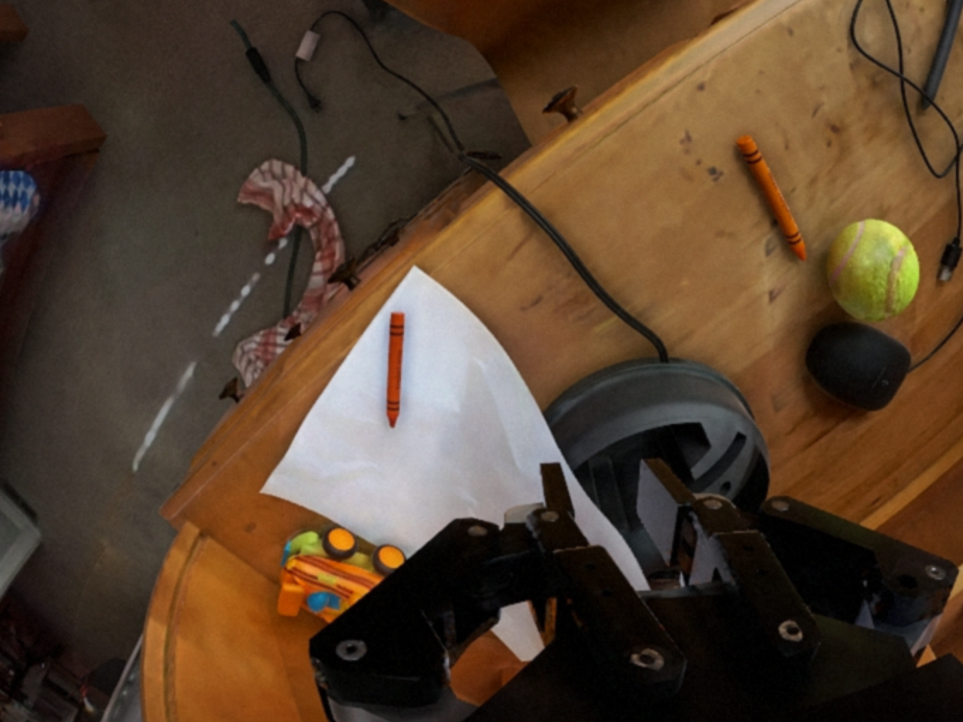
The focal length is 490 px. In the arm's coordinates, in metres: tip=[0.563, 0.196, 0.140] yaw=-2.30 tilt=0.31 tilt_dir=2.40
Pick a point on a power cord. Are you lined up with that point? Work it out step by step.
Power cord: pixel (624, 315)
Spot straight below the gripper: (557, 325)
Offset right in the image ≈ 0.036 m
Offset up in the image ≈ 0.012 m
Image right, in the arm's axes = (cos(yaw), sin(yaw)) = (cos(-2.30), sin(-2.30)) = (-0.666, -0.746)
Image up, in the arm's axes = (-sin(yaw), cos(yaw)) = (0.746, -0.666)
Move = offset right × image right + offset up × image up = 0.036 × (-0.666, -0.746) + 0.012 × (0.746, -0.666) = (-0.015, -0.035) m
Goal = tip + move = (0.563, 0.196) + (-0.015, -0.035) = (0.548, 0.161) m
Distance to move = √((-0.015)² + (-0.035)²) = 0.038 m
Lined up (within 0.02 m)? 0.038 ≥ 0.02, so no
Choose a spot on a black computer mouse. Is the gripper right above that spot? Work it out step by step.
Black computer mouse: pixel (842, 348)
Spot straight below the gripper: (557, 325)
Offset right in the image ≈ 0.192 m
Offset up in the image ≈ -0.005 m
Image right, in the arm's axes = (cos(yaw), sin(yaw)) = (cos(-2.30), sin(-2.30)) = (-0.666, -0.746)
Image up, in the arm's axes = (-sin(yaw), cos(yaw)) = (0.746, -0.666)
Move = offset right × image right + offset up × image up = 0.192 × (-0.666, -0.746) + (-0.005) × (0.746, -0.666) = (-0.132, -0.140) m
Goal = tip + move = (0.563, 0.196) + (-0.132, -0.140) = (0.431, 0.056) m
Distance to move = √((-0.132)² + (-0.140)²) = 0.192 m
Lined up (within 0.02 m)? 0.192 ≥ 0.02, so no
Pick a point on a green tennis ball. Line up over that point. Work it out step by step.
Green tennis ball: pixel (863, 269)
Spot straight below the gripper: (557, 325)
Offset right in the image ≈ 0.169 m
Offset up in the image ≈ 0.057 m
Image right, in the arm's axes = (cos(yaw), sin(yaw)) = (cos(-2.30), sin(-2.30)) = (-0.666, -0.746)
Image up, in the arm's axes = (-sin(yaw), cos(yaw)) = (0.746, -0.666)
Move = offset right × image right + offset up × image up = 0.169 × (-0.666, -0.746) + 0.057 × (0.746, -0.666) = (-0.070, -0.164) m
Goal = tip + move = (0.563, 0.196) + (-0.070, -0.164) = (0.493, 0.032) m
Distance to move = √((-0.070)² + (-0.164)²) = 0.178 m
Lined up to begin with (within 0.02 m)? 0.178 ≥ 0.02, so no
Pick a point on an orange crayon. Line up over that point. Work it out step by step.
Orange crayon: pixel (791, 239)
Spot straight below the gripper: (557, 325)
Offset right in the image ≈ 0.142 m
Offset up in the image ≈ 0.061 m
Image right, in the arm's axes = (cos(yaw), sin(yaw)) = (cos(-2.30), sin(-2.30)) = (-0.666, -0.746)
Image up, in the arm's axes = (-sin(yaw), cos(yaw)) = (0.746, -0.666)
Move = offset right × image right + offset up × image up = 0.142 × (-0.666, -0.746) + 0.061 × (0.746, -0.666) = (-0.049, -0.147) m
Goal = tip + move = (0.563, 0.196) + (-0.049, -0.147) = (0.514, 0.049) m
Distance to move = √((-0.049)² + (-0.147)²) = 0.155 m
Lined up to begin with (within 0.02 m)? 0.155 ≥ 0.02, so no
